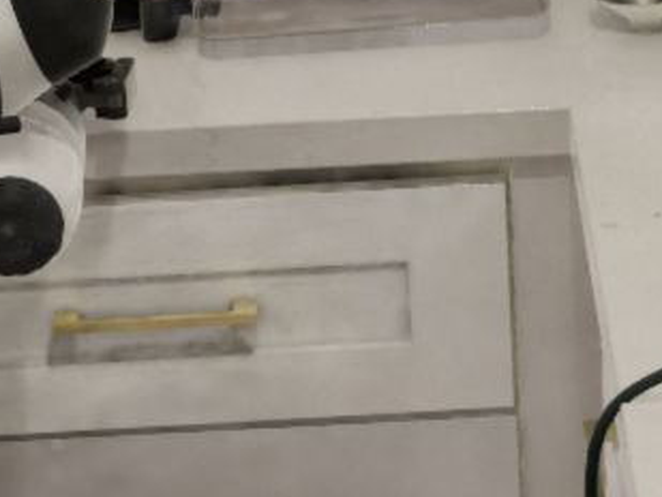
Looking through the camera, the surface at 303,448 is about 8 ft away.
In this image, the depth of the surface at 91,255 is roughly 7 ft.
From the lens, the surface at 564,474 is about 8 ft away.
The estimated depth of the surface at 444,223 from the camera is 7 ft.
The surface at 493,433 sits 8 ft from the camera.
